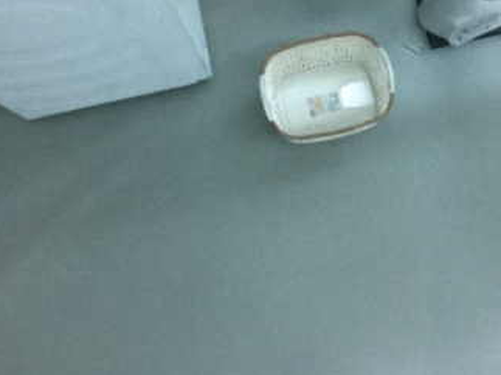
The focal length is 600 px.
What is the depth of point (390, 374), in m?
1.345
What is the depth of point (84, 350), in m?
1.377
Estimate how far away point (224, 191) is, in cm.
146.4
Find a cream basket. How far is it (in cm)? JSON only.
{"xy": [321, 89], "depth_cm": 151.8}
